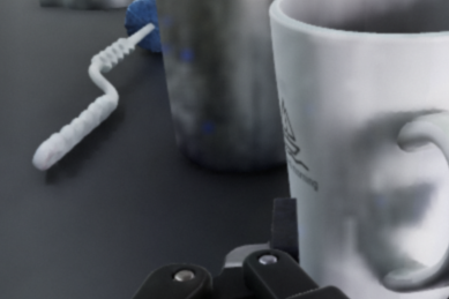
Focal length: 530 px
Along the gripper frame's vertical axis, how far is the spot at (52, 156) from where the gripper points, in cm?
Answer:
3.1 centimeters down.
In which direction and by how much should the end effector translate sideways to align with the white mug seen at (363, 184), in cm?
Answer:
0.6 centimeters to the left.
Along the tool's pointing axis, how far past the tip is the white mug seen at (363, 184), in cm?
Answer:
1.3 centimeters.
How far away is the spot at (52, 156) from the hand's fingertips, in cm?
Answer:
23.9 centimeters.
